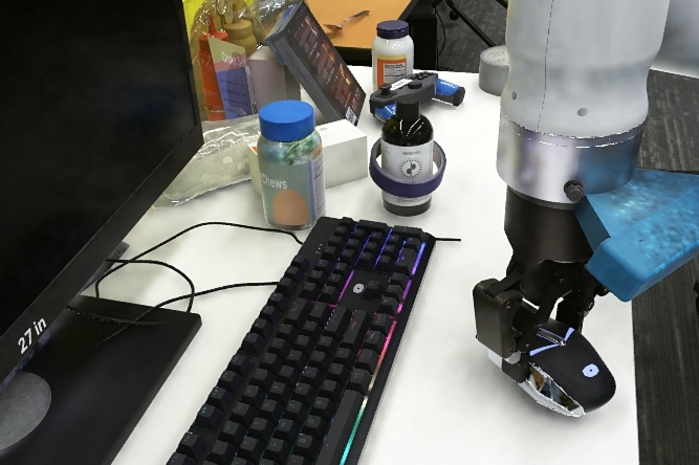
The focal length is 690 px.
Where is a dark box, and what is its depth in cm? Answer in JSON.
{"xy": [308, 68], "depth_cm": 93.3}
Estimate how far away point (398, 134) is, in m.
0.75
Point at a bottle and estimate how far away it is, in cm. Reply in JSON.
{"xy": [398, 159], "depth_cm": 76.3}
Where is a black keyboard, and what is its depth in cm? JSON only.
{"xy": [307, 416], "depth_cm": 53.9}
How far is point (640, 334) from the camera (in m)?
1.67
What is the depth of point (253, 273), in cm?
73.1
